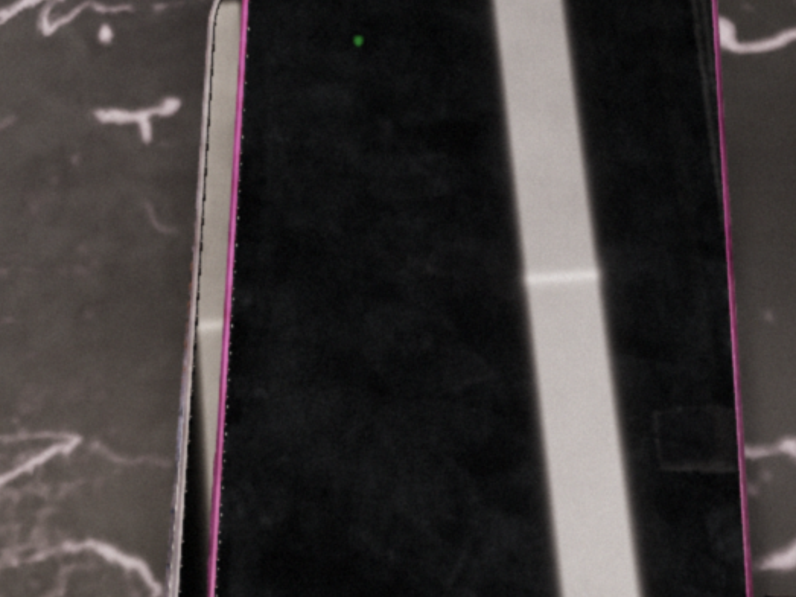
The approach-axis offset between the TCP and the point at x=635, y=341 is 42 mm.
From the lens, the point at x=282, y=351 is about 175 mm away.
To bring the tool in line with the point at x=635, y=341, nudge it right.
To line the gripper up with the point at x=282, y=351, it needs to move 8 mm to the left.
